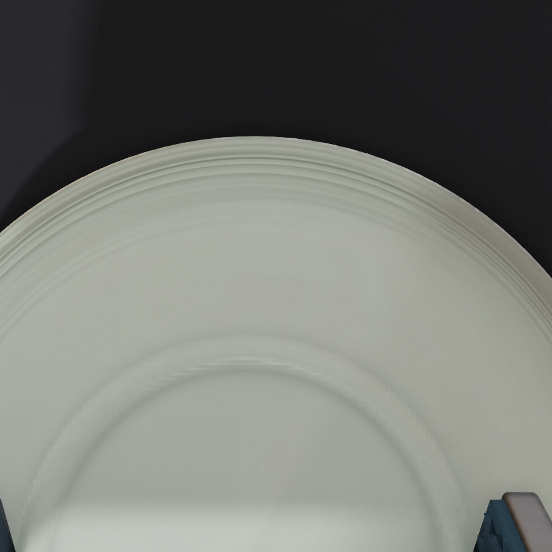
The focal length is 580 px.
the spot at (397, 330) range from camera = 4.6 inches
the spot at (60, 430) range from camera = 4.3 inches
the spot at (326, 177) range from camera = 6.1 inches
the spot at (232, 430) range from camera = 4.3 inches
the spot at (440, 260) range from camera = 5.4 inches
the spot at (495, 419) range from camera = 4.6 inches
